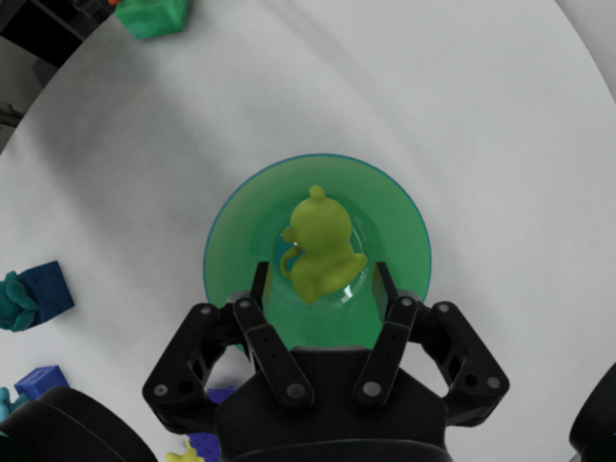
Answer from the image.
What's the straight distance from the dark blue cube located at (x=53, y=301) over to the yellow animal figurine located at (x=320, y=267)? 273 millimeters
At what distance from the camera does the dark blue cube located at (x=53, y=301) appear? 219 millimeters
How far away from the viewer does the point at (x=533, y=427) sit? 331 millimeters
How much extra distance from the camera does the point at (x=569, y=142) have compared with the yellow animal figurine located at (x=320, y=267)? 45 millimeters
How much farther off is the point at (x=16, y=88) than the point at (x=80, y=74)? 598 millimeters
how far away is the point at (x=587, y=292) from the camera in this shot 309 millimeters
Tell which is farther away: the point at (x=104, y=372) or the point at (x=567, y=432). the point at (x=567, y=432)
